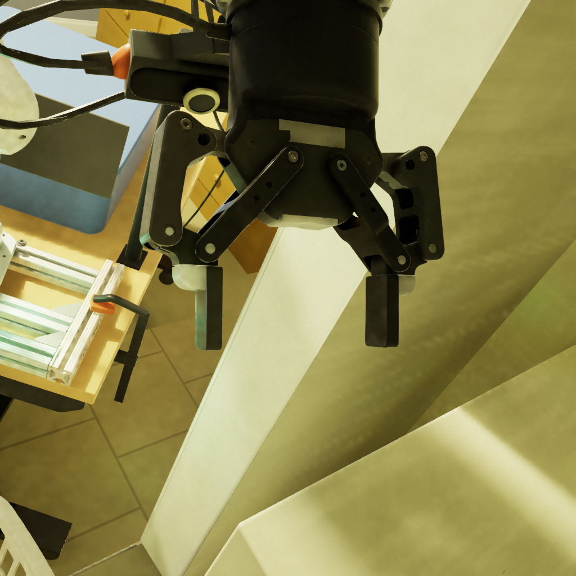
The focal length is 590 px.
Prompt: Is the point at (x=429, y=399) less than 700 millimetres from the camera? Answer in JSON.
Response: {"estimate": false}

Prompt: what depth is the point at (x=491, y=258) at
(Unit: millimetres) Answer in JSON.
Response: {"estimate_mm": 792}

Prompt: Is the point at (x=314, y=233) or the point at (x=350, y=25) the nearer one? Answer in JSON.
Response: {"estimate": "point at (x=350, y=25)"}

Prompt: Give me the depth of the point at (x=307, y=519). (Unit: millimetres) Answer in JSON.
Response: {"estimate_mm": 450}

Prompt: In the actual world, the point at (x=23, y=436) is how far from the point at (x=350, y=25) (millimetres)? Answer in JSON.
Response: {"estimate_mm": 1690}

